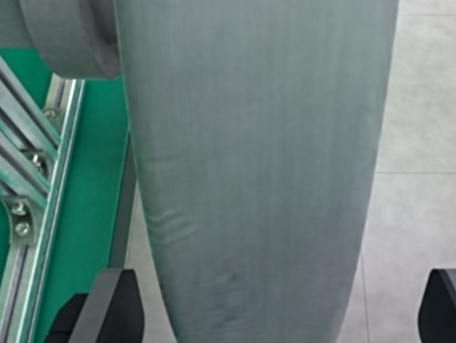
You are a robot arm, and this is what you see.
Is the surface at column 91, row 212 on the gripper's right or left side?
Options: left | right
left
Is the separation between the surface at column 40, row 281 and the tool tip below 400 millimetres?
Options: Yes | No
Yes
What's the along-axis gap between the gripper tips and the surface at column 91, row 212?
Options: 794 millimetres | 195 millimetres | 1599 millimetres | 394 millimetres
195 millimetres
